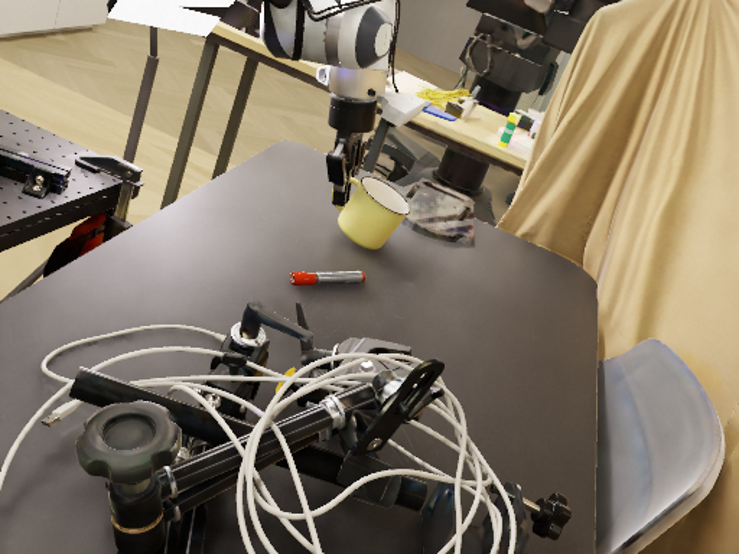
Which is nearest the camera out of the white usb cable at pixel 269,498 and the yellow mug at pixel 363,209?
=> white usb cable
Does the point at 459,282 appear closer to the camera than the point at 197,481 in this picture? Answer yes or no.
=> No.
hey which is further back, the white usb cables at pixel 295,475 or the black mounting equipment at pixel 243,338
=> black mounting equipment
Determine the distance from the white usb cables at pixel 295,475 to the black mounting equipment at pixel 243,338. I need it in centimetres. Number only.
=> 21.2
Which lies at the greater depth: the point at 117,494 or the point at 692,390?
=> point at 692,390
Checking: how far is the point at 217,250 from my camera right now? I need it in centimetres. Number only.
=> 123.4
In terms of distance to the camera, which is greater: the point at 295,396 or the point at 68,357?
=> point at 68,357
The white usb cable at pixel 269,498 is how far from the yellow mug at pixel 363,209? I need it in centimetres. Number only.
=> 77.3
